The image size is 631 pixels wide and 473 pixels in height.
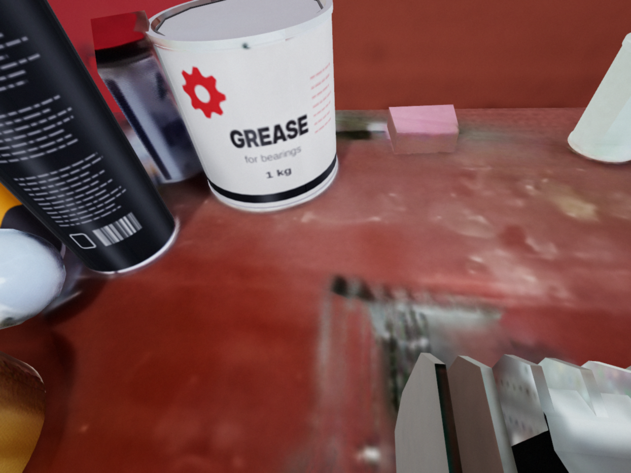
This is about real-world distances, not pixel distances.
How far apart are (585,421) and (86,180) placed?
8.51 inches

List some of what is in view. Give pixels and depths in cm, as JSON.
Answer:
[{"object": "small pink box", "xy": [406, 121], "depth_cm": 28.4}, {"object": "white tin", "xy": [265, 165], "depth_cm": 21.7}]

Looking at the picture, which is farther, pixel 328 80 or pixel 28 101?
pixel 328 80

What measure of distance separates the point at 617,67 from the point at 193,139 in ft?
1.010

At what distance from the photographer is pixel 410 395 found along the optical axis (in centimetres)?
10.0

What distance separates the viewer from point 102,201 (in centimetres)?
17.9

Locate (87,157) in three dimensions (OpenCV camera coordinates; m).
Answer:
(-0.118, -0.041, 0.164)

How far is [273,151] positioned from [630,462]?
0.657 feet

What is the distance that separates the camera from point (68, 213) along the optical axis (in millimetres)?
174

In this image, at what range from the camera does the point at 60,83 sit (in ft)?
0.474

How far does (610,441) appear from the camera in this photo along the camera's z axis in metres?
0.062

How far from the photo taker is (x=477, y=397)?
0.071 m

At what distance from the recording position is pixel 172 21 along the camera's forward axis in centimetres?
20.3

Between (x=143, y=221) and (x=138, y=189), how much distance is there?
2.1cm

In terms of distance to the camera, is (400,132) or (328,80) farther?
(400,132)

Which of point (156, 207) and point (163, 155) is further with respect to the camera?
point (163, 155)

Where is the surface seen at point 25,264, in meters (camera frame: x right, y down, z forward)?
(-0.156, 0.015, 0.170)

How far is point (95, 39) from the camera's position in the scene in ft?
0.582
